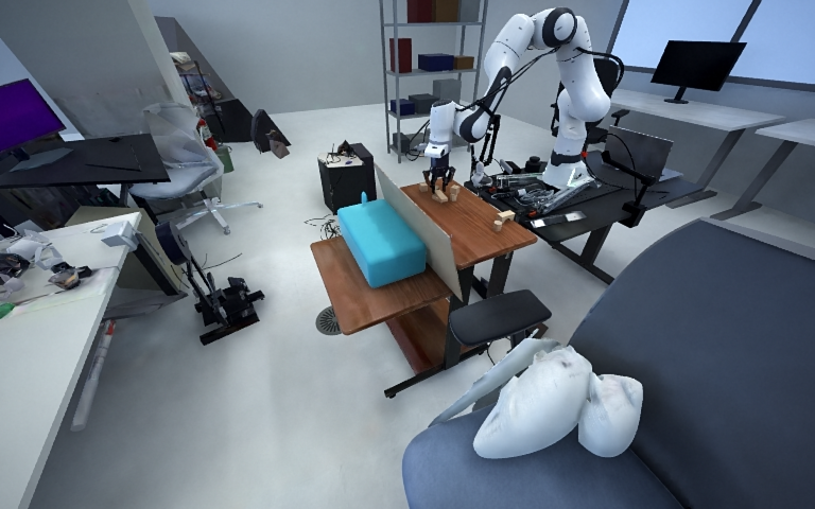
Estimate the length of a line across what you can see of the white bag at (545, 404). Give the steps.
Real size ~ 27.0 cm
Edges: (518, 455), (574, 350)
Apparent size = sqrt((574 - 518)**2 + (455 - 350)**2) = 119 px
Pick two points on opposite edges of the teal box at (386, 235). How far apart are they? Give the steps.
Real size ~ 24.5 cm
Edges: (352, 254), (407, 224)
Apparent size = sqrt((407 - 352)**2 + (254 - 224)**2) = 63 px
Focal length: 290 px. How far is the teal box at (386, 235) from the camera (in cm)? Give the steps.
Depth = focal length * real size / apparent size = 290 * 24.5 / 63 = 112.8 cm
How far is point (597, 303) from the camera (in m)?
0.68
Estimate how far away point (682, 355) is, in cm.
58.7
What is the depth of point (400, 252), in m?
0.98
